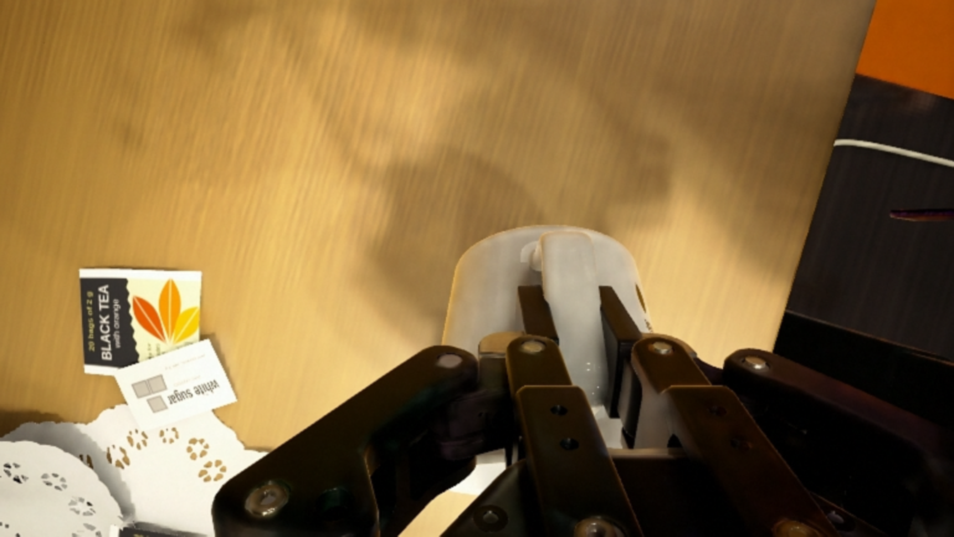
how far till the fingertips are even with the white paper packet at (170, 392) Roughly 4.1 in.
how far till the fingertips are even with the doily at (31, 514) Roughly 3.6 in.
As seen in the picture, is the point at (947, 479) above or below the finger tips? The point at (947, 479) appears below the finger tips in the picture.
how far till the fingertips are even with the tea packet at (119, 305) Roughly 4.8 in.
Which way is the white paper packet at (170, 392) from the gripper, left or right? left
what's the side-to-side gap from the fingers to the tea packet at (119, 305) Estimate: 8.3 in left.
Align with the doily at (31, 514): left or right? Easy: left.
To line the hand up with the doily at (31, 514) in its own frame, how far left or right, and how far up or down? Move 10.3 in left and 6.2 in down.
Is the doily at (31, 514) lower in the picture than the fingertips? Yes.
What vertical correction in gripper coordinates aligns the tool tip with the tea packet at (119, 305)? Shift 1.9 in down.
